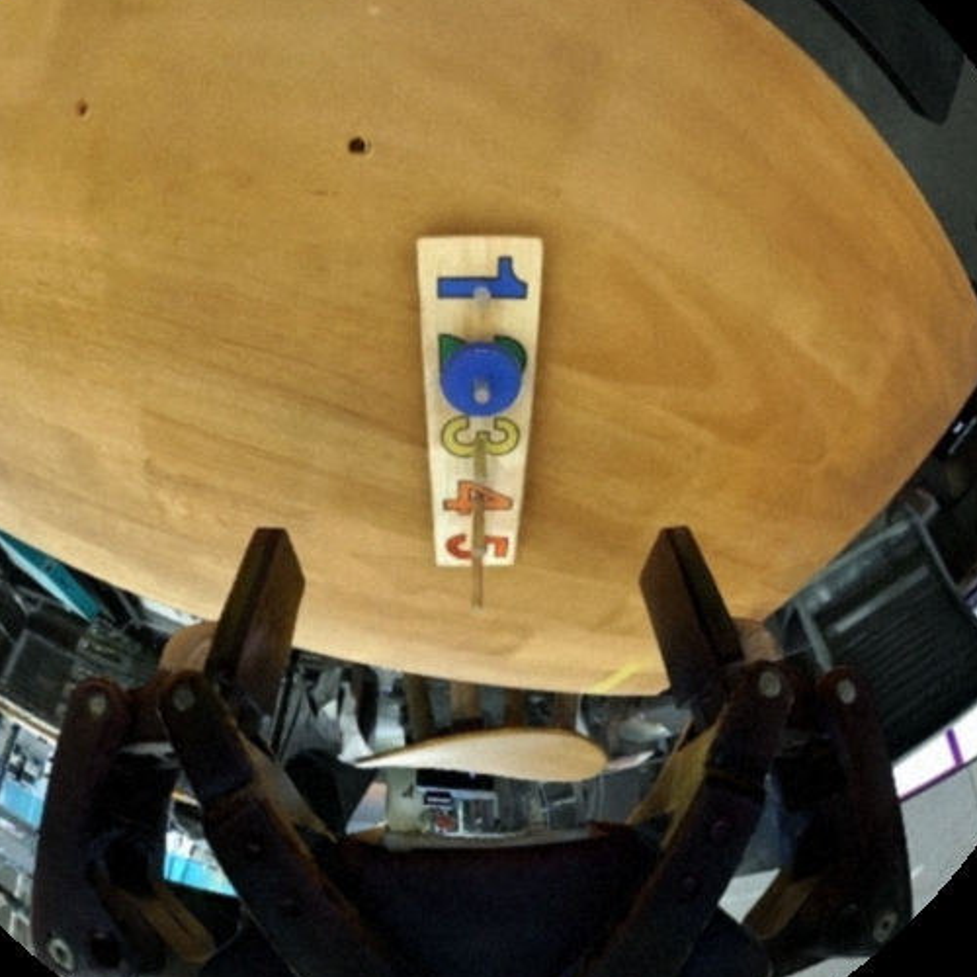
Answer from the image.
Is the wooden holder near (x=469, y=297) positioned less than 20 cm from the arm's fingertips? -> Yes.
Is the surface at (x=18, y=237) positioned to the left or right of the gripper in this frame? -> left
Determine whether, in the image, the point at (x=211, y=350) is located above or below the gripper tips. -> Above.
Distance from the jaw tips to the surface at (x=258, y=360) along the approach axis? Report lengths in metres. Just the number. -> 0.128
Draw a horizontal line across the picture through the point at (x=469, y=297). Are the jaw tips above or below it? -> Below.
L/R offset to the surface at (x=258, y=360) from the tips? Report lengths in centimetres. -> left by 10.9
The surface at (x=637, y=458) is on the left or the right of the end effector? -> right
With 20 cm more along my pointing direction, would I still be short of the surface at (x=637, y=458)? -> No.
